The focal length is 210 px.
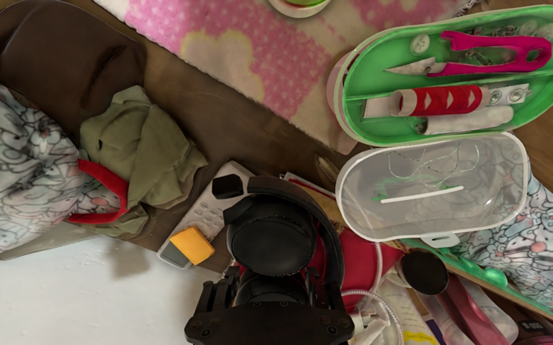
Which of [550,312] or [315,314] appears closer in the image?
[315,314]

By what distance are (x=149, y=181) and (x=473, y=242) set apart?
37.1 cm

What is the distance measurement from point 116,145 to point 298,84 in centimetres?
18.2

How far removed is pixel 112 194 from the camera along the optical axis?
0.223 metres

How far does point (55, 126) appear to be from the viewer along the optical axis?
184 mm

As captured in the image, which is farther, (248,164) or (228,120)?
(248,164)

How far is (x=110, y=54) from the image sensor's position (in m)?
0.173

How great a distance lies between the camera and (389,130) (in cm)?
15.6

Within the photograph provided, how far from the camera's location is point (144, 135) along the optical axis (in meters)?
0.192

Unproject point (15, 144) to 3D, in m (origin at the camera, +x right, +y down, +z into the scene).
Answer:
(-0.209, -0.022, 0.165)

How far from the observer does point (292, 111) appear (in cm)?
20.7

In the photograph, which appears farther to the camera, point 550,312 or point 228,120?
point 550,312

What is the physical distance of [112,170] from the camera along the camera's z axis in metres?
0.204

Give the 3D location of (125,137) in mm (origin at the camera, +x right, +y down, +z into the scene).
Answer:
(-140, -33, 190)

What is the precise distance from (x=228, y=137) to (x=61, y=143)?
0.148 metres

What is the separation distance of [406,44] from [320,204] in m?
0.143

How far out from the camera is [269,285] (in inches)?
6.98
